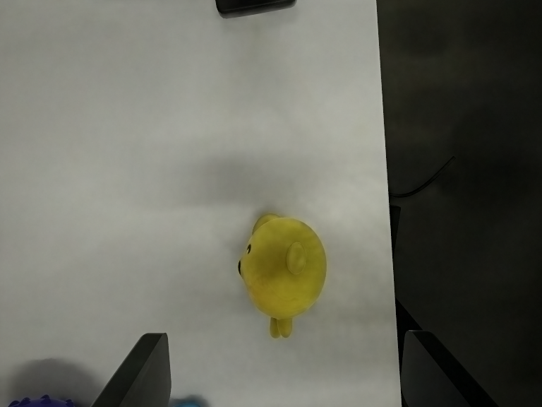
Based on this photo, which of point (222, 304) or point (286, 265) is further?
point (222, 304)

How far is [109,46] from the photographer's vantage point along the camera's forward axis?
16.7cm

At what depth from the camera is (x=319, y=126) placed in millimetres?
174

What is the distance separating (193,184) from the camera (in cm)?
18.1

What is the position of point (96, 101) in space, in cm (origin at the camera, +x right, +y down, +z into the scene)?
(-10.8, -6.3, 17.3)

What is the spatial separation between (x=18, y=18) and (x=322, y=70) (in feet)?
0.60

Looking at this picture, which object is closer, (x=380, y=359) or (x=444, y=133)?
(x=380, y=359)

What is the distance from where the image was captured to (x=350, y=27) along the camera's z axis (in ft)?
0.54

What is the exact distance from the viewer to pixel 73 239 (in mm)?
189

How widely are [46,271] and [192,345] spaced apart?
0.373ft

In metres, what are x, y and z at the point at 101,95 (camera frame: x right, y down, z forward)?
(-0.105, -0.067, 0.172)

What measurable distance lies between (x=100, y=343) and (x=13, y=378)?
7.6 centimetres

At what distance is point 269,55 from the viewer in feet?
0.55

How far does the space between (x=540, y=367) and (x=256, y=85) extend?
1.31 m

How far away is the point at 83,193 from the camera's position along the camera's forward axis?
0.18 m

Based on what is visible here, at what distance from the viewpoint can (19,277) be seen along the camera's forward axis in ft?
0.64

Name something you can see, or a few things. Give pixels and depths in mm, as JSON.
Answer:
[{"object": "yellow toy animal", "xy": [281, 276], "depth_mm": 111}]

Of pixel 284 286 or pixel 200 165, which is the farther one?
pixel 200 165
